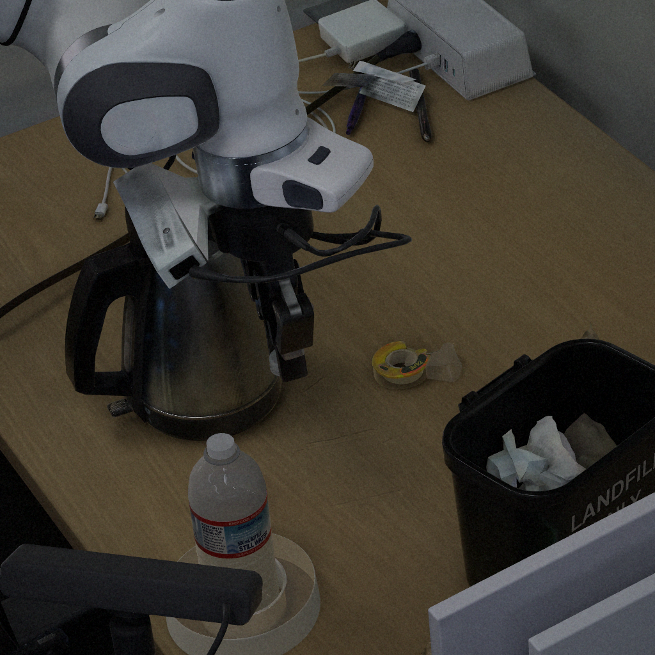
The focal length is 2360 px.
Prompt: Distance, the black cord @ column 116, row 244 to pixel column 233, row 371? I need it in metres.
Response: about 0.32 m

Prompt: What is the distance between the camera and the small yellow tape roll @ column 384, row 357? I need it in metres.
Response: about 2.21 m

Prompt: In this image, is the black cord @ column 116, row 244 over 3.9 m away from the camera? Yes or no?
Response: no

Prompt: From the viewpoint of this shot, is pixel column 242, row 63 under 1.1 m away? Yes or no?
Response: no

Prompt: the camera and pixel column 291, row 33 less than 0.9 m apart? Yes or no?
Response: no

